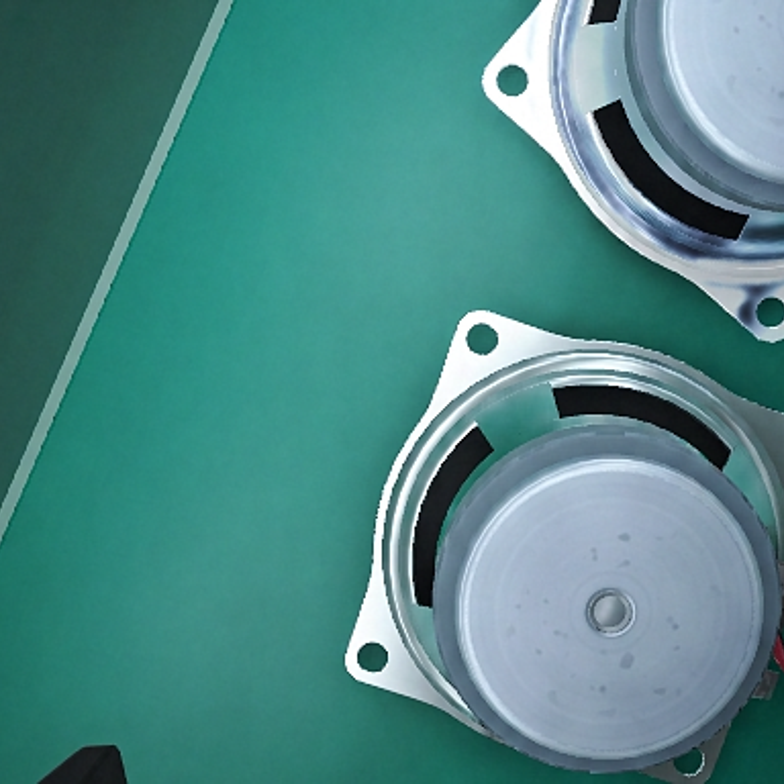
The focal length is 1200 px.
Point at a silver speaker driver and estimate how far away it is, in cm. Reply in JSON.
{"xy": [593, 472], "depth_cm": 15.5}
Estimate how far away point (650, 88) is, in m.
0.15
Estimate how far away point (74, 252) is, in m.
0.19
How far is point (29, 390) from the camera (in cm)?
18.8
